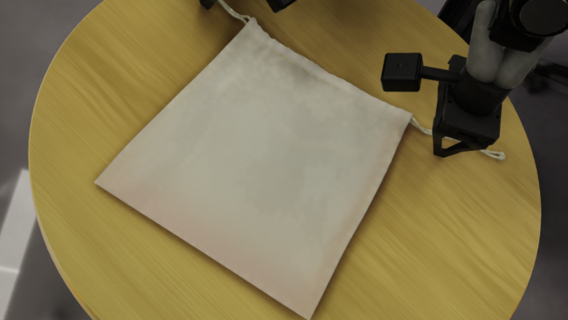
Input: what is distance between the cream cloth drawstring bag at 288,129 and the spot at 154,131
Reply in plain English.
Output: About 0.155 meters apart.
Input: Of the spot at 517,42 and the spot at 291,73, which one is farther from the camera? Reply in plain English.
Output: Farther: the spot at 291,73
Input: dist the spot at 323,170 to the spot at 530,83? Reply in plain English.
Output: Close to 1.281 meters.
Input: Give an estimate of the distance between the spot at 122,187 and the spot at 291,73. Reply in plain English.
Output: 0.258 meters or so.
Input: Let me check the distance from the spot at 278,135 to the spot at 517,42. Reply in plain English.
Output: About 0.282 meters, straight-line.
